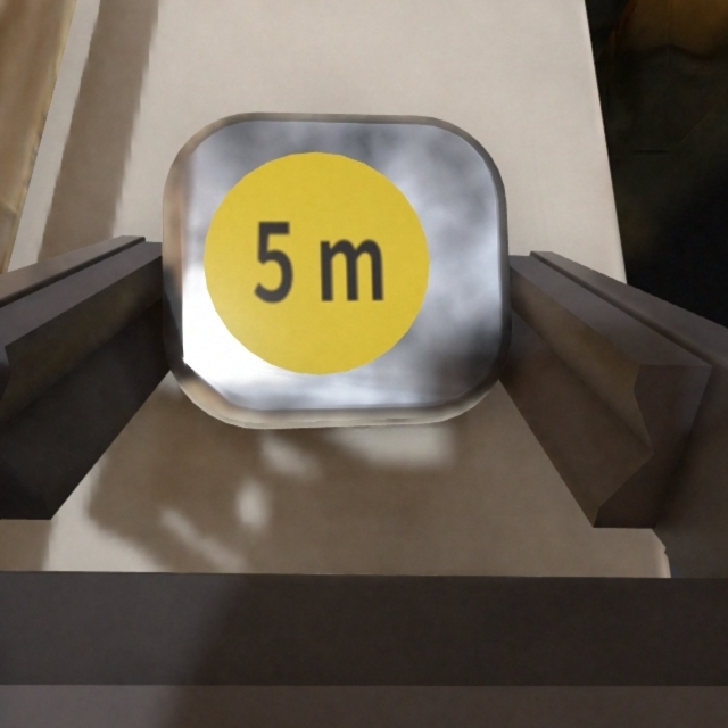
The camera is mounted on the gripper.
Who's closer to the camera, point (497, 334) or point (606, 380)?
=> point (606, 380)
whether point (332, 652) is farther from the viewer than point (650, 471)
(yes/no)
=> no
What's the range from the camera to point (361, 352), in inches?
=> roughly 3.3 in
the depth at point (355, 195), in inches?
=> roughly 3.3 in
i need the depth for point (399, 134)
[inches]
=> roughly 3.4 in
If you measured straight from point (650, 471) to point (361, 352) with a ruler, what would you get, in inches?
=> roughly 1.8 in
